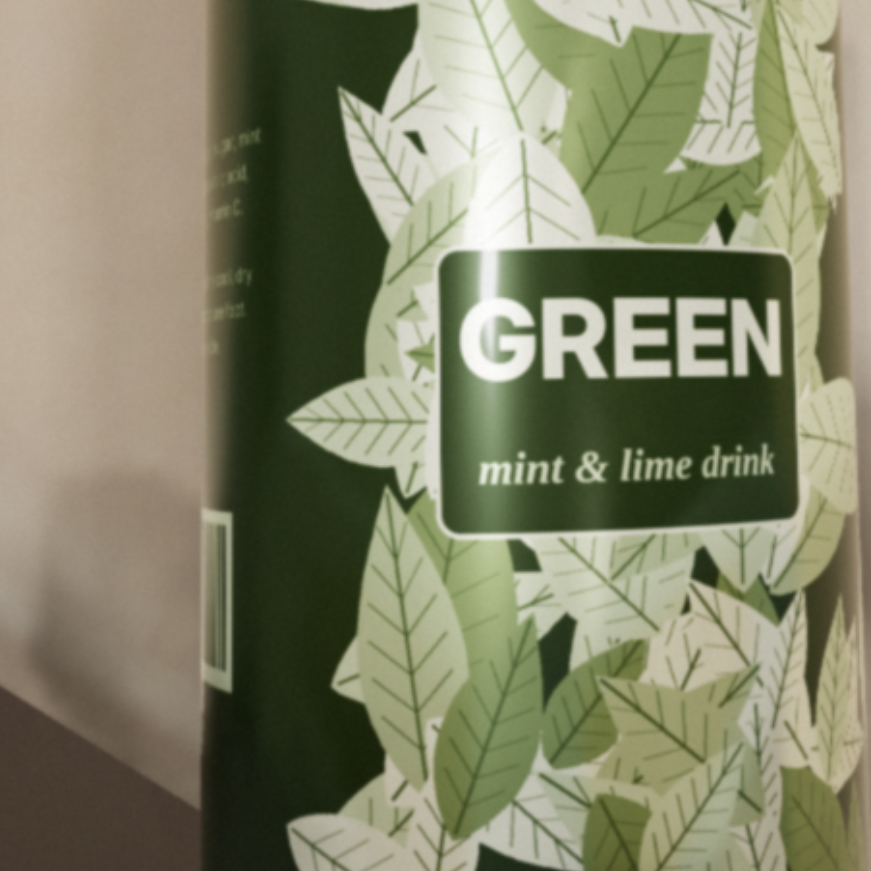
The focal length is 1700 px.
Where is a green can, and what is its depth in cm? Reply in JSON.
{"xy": [479, 141], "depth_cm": 14.5}
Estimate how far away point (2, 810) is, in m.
0.43
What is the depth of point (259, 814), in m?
0.15
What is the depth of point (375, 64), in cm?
14.8
